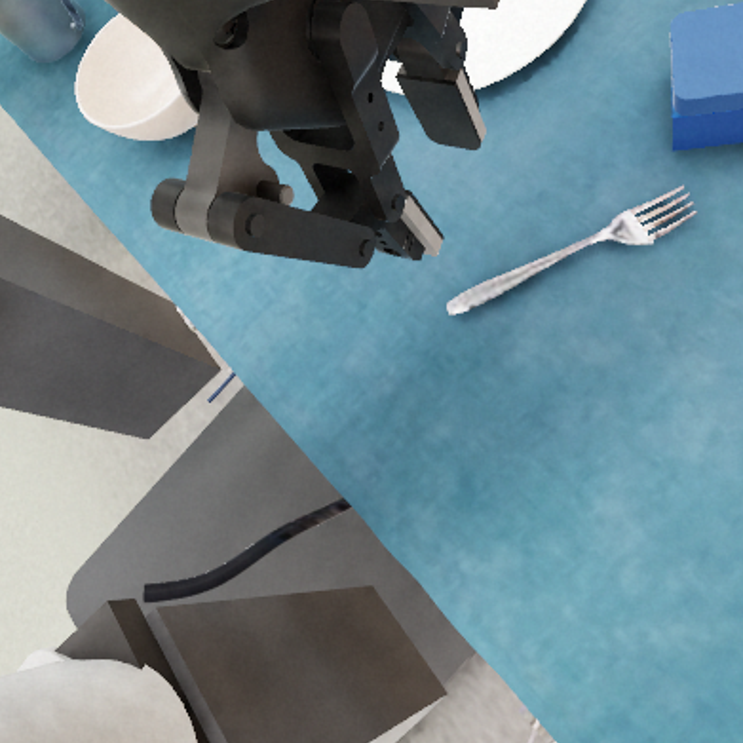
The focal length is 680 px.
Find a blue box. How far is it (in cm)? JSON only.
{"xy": [740, 61], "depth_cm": 38.0}
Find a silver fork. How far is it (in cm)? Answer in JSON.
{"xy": [620, 227], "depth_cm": 42.2}
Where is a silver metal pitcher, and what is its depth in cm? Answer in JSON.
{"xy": [31, 19], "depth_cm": 60.6}
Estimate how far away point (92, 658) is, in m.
0.424
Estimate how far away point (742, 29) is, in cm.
38.6
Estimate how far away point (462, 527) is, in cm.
40.2
